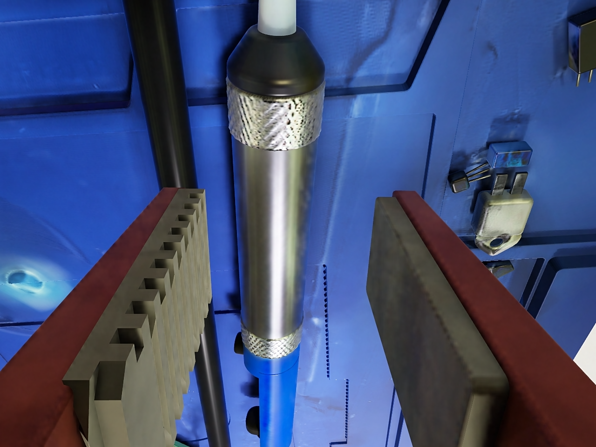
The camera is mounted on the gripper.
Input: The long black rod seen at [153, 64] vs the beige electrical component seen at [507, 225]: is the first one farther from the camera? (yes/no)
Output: no
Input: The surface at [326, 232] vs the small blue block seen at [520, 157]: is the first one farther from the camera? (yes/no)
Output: yes
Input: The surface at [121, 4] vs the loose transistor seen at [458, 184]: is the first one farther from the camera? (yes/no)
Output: no
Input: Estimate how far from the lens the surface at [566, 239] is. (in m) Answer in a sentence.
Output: The distance between the lens and the surface at [566, 239] is 0.132 m.
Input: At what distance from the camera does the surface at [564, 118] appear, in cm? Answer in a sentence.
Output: The camera sees the surface at [564, 118] at a depth of 10.8 cm.
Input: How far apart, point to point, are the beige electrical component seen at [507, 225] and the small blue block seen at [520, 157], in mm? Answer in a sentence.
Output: The Euclidean distance from the beige electrical component seen at [507, 225] to the small blue block seen at [520, 157] measures 20 mm.
